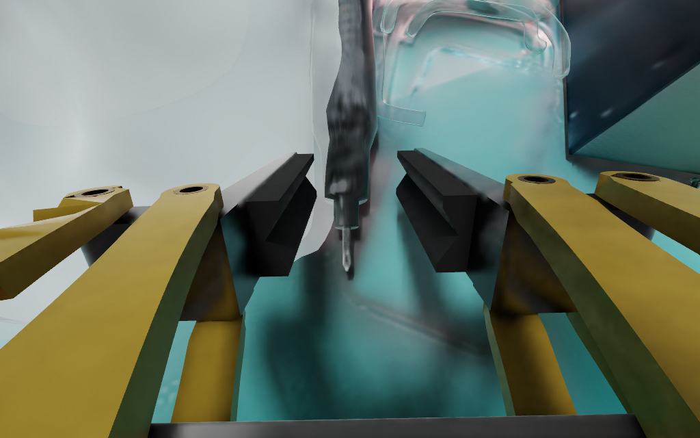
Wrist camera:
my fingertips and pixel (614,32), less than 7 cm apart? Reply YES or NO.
NO

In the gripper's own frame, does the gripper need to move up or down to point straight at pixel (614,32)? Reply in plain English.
In the gripper's frame, the vertical direction toward pixel (614,32) is up.

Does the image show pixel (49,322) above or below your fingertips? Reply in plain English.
Pixel (49,322) appears below the fingertips in the image.

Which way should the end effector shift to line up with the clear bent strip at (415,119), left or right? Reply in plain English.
Compared with the jaws, the clear bent strip at (415,119) is off to the right.

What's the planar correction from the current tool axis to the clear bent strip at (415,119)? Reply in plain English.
To line the gripper up with the clear bent strip at (415,119) in its own frame, it should move 3.1 cm right and 2.3 cm up.

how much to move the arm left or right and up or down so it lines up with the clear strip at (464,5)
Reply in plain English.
Getting the TCP in line with the clear strip at (464,5) takes 7.0 cm right and 8.8 cm up.

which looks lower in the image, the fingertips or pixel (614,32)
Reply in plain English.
The fingertips are lower in the image.

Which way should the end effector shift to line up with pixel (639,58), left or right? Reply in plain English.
With respect to the fingers, pixel (639,58) is located on the right.

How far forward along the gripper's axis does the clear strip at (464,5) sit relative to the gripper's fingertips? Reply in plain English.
In the gripper's forward direction, the gap from the tips to the clear strip at (464,5) measures 8.9 cm.

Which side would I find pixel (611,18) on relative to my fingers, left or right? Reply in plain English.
Horizontally, pixel (611,18) is offset from the gripper to the right.

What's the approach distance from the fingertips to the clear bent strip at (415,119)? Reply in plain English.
Depth-wise, along the approach, the clear bent strip at (415,119) lies in front of the fingers by 2.5 cm.

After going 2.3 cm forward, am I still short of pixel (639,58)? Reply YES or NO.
NO

